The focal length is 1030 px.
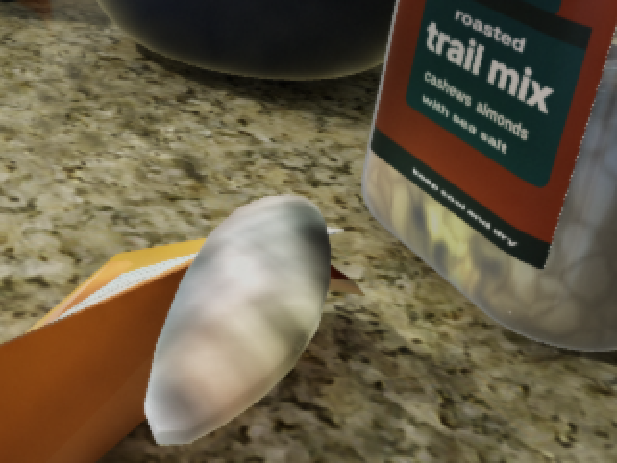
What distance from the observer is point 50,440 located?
190mm

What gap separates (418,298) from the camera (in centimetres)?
30.7

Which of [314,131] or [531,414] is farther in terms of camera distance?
[314,131]

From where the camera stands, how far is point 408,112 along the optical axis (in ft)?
1.050

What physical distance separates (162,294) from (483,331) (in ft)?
0.392

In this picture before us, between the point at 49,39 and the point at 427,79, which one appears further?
the point at 49,39

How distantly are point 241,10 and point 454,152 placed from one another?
0.147m

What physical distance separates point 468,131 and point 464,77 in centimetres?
1.5

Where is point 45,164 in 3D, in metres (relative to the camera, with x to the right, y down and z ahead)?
(-0.091, -0.023, 0.351)

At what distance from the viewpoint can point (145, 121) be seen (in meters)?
0.401

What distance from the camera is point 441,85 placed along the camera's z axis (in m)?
0.305

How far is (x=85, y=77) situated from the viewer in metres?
0.436

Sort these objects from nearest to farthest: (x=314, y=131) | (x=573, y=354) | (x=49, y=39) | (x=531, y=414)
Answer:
(x=531, y=414) → (x=573, y=354) → (x=314, y=131) → (x=49, y=39)

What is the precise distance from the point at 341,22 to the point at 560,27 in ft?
0.572

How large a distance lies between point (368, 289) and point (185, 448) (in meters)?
0.097

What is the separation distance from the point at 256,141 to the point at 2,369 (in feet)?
0.807

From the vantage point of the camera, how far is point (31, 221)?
0.312m

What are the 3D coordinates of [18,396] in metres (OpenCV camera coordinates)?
(-0.049, 0.028, 0.171)

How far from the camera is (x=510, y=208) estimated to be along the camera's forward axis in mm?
283

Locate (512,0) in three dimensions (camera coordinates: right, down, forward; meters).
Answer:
(0.053, -0.060, 0.275)

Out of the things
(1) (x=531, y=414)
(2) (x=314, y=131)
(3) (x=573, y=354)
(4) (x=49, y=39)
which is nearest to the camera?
(1) (x=531, y=414)

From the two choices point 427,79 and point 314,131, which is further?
point 314,131

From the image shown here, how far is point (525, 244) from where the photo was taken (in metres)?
0.281
